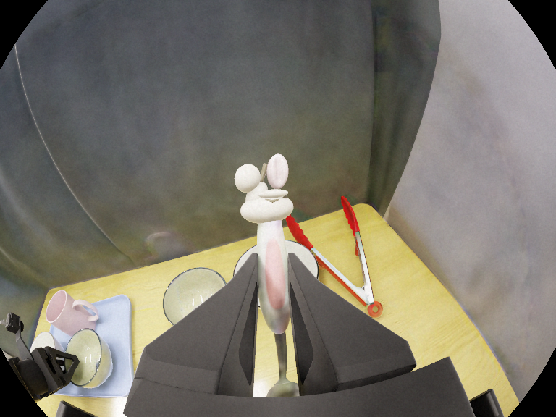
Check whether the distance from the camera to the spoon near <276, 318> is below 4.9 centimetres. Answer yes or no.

no

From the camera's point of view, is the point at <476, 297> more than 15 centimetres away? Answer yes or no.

yes

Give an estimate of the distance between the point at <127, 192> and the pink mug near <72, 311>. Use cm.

The 3D distance between the point at <127, 192> and the pink mug near <72, 311> comes to 27.5 centimetres.

